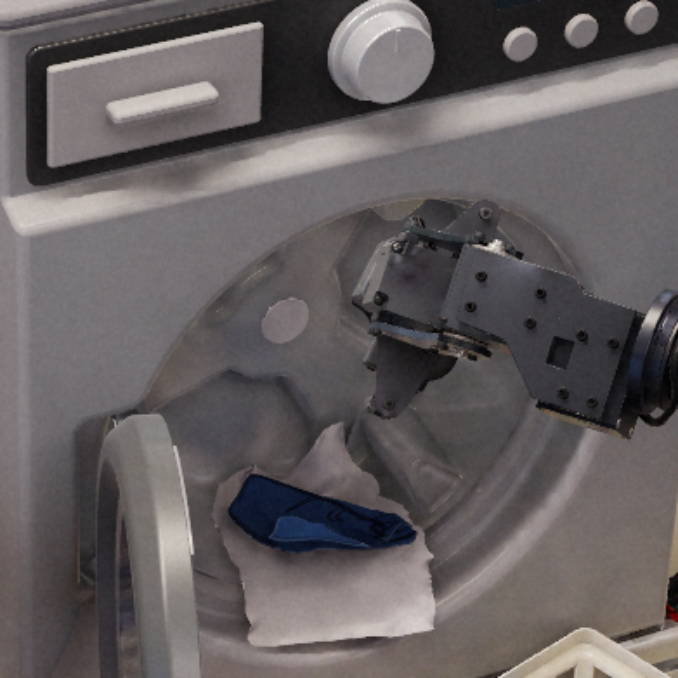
| distance from camera to the point at (403, 328) (m) | 1.53 |
| distance from camera to the point at (387, 515) (m) | 1.93 |
| distance from camera to the point at (600, 401) (m) | 1.47 |
| distance from camera to the point at (155, 638) (m) | 1.57 |
| distance from camera to the point at (137, 359) (m) | 1.74 |
